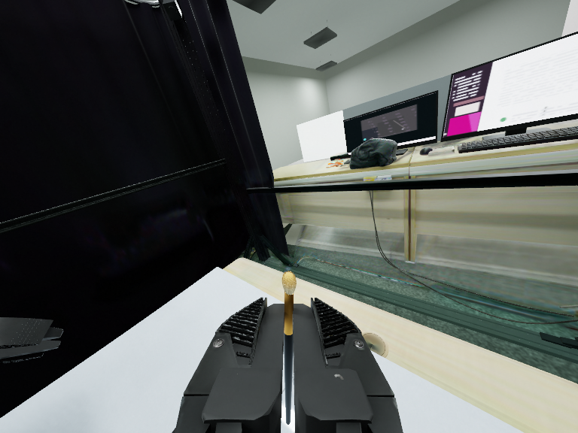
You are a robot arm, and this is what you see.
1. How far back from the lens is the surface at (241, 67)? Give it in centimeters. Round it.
Close to 107 cm.
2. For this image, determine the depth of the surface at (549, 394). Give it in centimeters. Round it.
Depth: 24 cm.
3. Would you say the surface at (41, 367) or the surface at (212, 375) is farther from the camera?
The surface at (41, 367), by depth.
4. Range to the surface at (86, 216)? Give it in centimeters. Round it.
Close to 111 cm.
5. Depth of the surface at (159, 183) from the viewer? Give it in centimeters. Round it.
107 cm from the camera.
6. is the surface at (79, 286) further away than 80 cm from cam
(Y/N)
Y.
